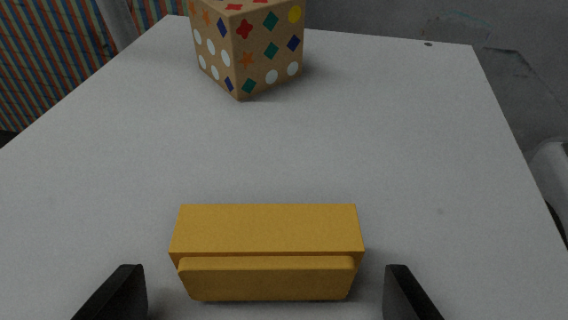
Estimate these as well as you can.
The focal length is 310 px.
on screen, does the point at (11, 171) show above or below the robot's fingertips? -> above
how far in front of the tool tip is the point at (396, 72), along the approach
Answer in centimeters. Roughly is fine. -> 14 centimeters
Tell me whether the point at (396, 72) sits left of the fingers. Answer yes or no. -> no
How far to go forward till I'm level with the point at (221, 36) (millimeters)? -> 90 millimeters
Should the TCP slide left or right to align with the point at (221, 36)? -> left
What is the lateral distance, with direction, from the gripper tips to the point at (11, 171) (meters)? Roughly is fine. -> 0.14 meters left
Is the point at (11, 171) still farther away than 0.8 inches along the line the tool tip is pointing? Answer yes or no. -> yes
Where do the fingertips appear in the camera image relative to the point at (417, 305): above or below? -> above
